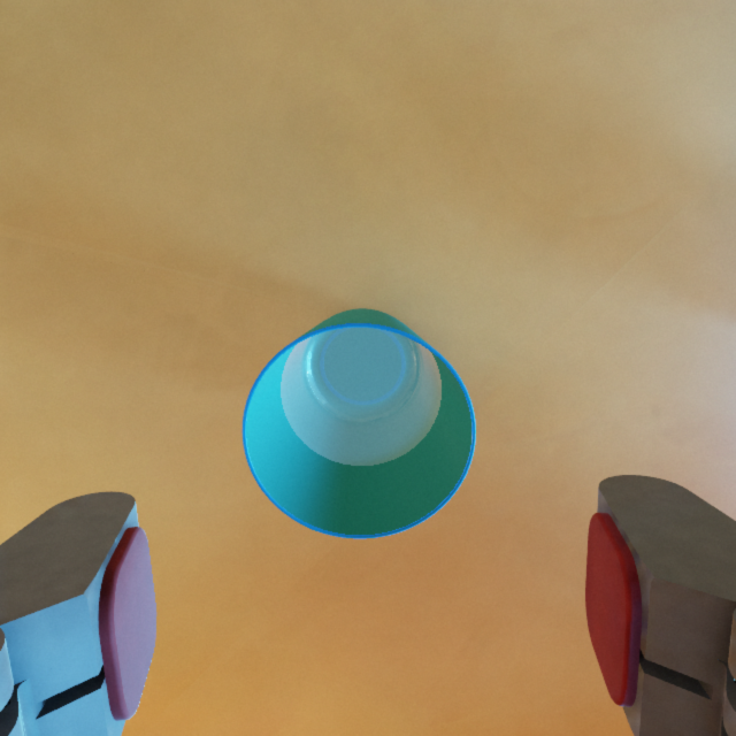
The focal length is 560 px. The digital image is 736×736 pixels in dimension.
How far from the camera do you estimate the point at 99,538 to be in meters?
0.112

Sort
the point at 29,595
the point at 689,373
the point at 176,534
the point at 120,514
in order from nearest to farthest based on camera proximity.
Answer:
the point at 29,595
the point at 120,514
the point at 689,373
the point at 176,534

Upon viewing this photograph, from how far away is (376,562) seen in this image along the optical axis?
0.992 feet

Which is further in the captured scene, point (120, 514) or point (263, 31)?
point (263, 31)

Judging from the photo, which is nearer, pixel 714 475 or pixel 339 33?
pixel 339 33

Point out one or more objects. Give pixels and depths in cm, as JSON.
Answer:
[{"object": "teal plastic cup", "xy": [342, 401], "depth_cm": 23.3}]

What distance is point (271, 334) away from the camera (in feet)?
0.873

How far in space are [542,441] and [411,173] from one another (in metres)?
0.143

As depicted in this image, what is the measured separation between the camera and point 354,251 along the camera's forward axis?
25.5cm

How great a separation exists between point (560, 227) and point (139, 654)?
0.739 feet

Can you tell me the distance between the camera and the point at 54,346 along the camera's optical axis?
0.268 metres

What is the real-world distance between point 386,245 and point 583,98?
0.333ft

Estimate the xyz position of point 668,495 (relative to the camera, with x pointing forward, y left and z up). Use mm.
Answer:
(123, -65, -28)

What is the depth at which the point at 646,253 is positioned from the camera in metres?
0.254

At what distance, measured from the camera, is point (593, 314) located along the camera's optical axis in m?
0.262

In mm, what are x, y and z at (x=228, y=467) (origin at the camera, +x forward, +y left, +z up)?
(286, 71, -50)

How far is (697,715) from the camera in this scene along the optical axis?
92 millimetres

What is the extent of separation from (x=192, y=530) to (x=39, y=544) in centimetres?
19.5
